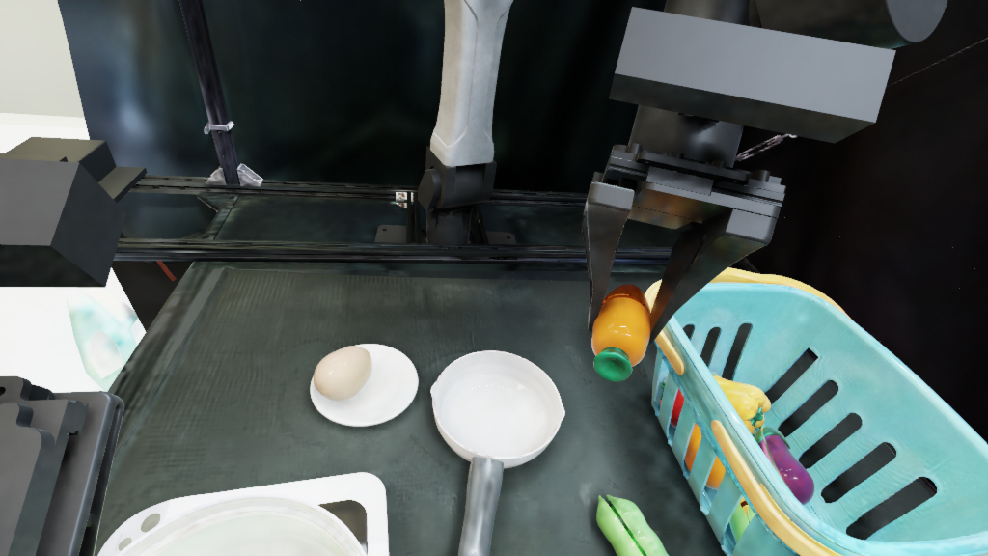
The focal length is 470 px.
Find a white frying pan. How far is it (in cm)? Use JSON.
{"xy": [517, 397], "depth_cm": 46.7}
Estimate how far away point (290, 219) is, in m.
0.68
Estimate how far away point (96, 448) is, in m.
0.14
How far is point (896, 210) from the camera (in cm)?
49.4
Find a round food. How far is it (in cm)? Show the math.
Location: (343, 369)
Edges: (321, 395), (366, 349)
Size in pixels = √((366 − 321)² + (395 − 349)²) = 64 px
Physical size ≈ 5.6 cm
Depth = focal length × physical size ÷ size in pixels = 470 × 5.6 ÷ 64 = 41.1 cm
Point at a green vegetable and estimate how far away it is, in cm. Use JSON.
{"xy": [608, 525], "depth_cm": 35.7}
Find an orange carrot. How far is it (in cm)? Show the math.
Location: (617, 320)
Edges: (607, 380), (631, 299)
Size in pixels = √((631 − 607)² + (380 − 299)²) = 84 px
Physical size ≈ 5.4 cm
Depth = focal length × physical size ÷ size in pixels = 470 × 5.4 ÷ 84 = 30.2 cm
